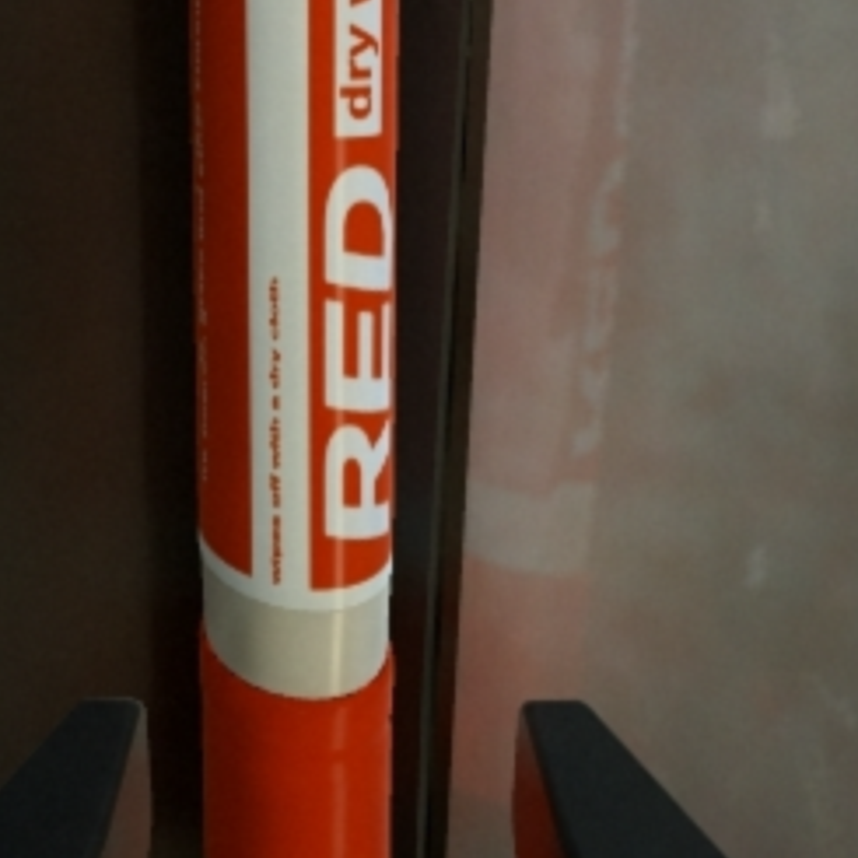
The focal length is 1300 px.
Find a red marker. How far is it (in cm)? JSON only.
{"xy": [267, 85], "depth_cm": 10.5}
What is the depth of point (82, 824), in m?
0.069
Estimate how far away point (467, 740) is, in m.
0.135
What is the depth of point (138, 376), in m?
0.119
